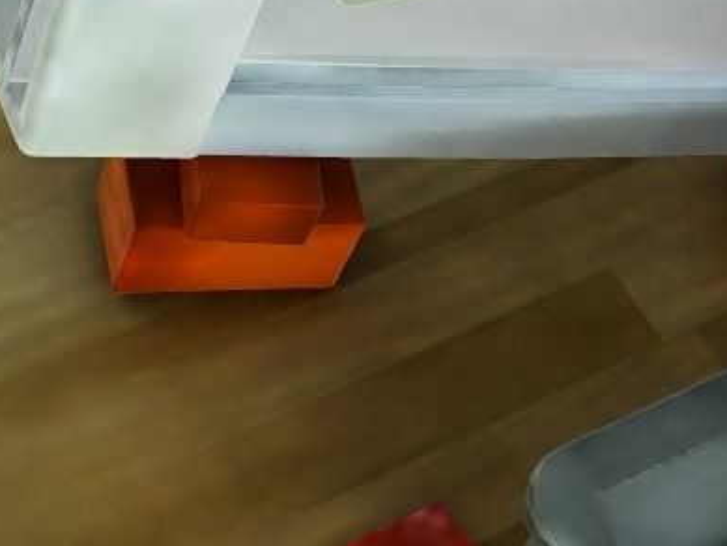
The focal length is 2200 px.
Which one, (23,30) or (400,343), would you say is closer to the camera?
(23,30)

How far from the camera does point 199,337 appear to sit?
57.7cm

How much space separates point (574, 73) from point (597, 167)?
85mm

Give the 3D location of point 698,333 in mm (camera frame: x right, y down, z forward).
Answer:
(95, 17, 625)

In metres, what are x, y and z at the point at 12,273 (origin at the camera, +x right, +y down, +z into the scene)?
(-0.091, 0.000, 0.570)

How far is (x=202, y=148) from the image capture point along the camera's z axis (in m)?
0.54

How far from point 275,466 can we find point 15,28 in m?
0.13

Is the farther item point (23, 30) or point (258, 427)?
point (258, 427)

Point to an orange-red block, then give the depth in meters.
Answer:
(296,201), 0.543 meters

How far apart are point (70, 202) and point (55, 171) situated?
0.01m

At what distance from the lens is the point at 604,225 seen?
2.085 feet

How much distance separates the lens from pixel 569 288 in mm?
620

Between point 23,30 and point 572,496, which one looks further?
point 23,30

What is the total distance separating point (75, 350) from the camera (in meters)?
0.56

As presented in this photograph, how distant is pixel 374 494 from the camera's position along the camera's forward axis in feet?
1.86

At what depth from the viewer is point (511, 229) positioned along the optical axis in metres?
0.62

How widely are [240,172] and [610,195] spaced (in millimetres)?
143

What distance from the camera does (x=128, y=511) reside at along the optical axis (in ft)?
1.79
